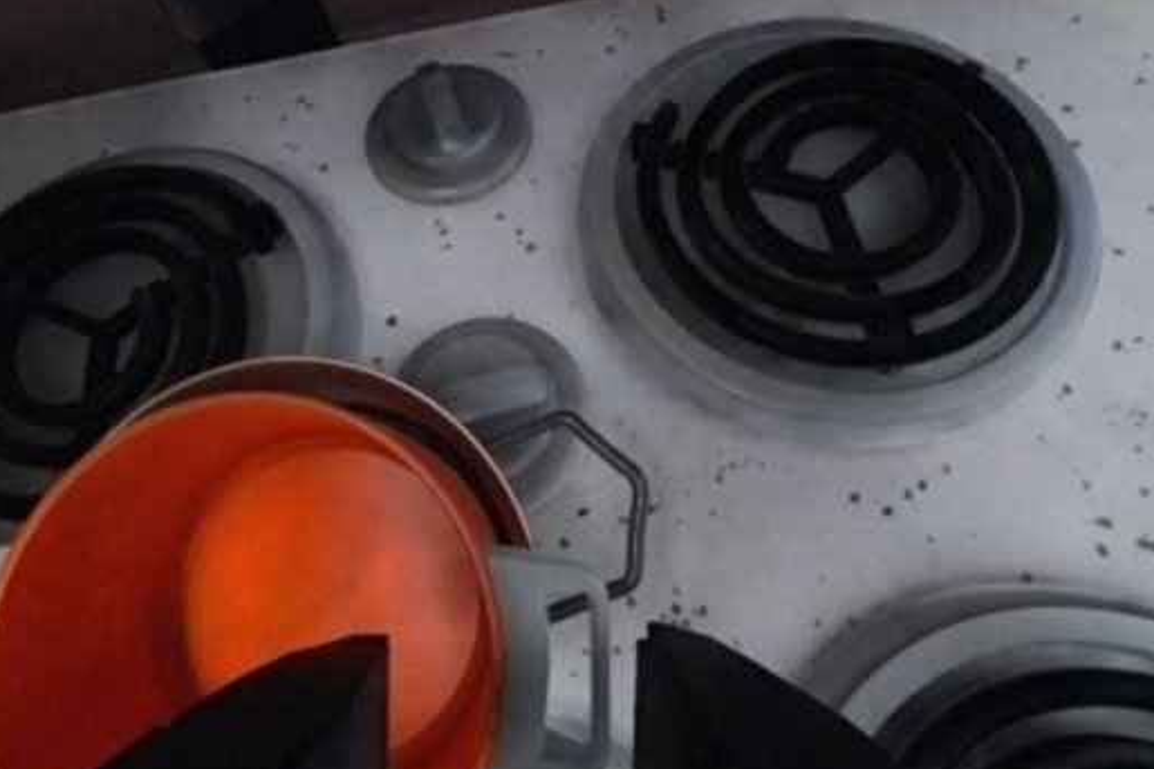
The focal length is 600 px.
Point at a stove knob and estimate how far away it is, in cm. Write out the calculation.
Location: (467, 124)
Endpoints: (394, 95), (497, 147)
Size in pixels = sqrt((497 - 394)^2 + (147 - 95)^2) = 115 px
Real size: about 3.7 cm
Depth = focal length * real size / size in pixels = 600 * 3.7 / 115 = 19.3 cm
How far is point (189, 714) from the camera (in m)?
0.060
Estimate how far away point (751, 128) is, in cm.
16.1
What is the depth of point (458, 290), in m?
0.173
